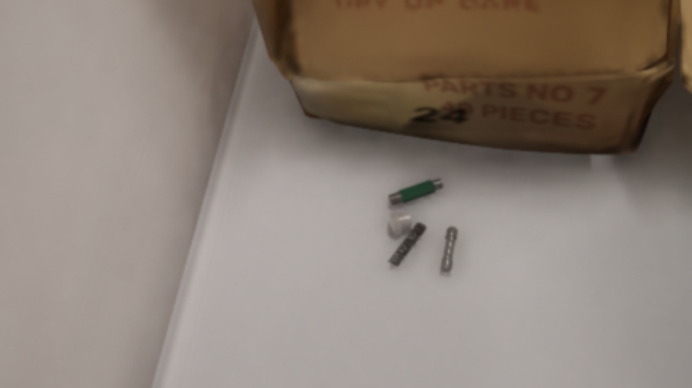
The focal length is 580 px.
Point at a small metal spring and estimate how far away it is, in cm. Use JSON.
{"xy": [412, 240], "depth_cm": 24.4}
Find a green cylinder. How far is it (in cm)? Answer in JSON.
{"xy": [404, 198], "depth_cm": 25.6}
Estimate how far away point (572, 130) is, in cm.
23.6
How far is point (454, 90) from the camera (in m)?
0.23
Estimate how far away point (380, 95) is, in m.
0.25
